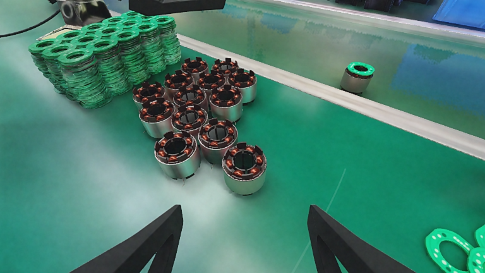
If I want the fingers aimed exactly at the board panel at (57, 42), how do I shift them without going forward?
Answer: The planar move that aligns the end effector with the board panel at (57, 42) is 29 cm to the left and 9 cm up.
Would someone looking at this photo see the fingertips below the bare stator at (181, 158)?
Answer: Yes.
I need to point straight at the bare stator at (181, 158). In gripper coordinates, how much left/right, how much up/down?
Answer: To line the gripper up with the bare stator at (181, 158) in its own frame, it should move 6 cm to the left and 2 cm down.
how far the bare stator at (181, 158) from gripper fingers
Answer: The bare stator at (181, 158) is located 11 cm from the end effector's fingertips.
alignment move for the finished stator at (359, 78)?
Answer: To point right at the finished stator at (359, 78), I need to shift 19 cm to the right and 4 cm up.
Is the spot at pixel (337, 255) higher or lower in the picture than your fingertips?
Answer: In the picture, the spot at pixel (337, 255) appears lower than the fingertips.
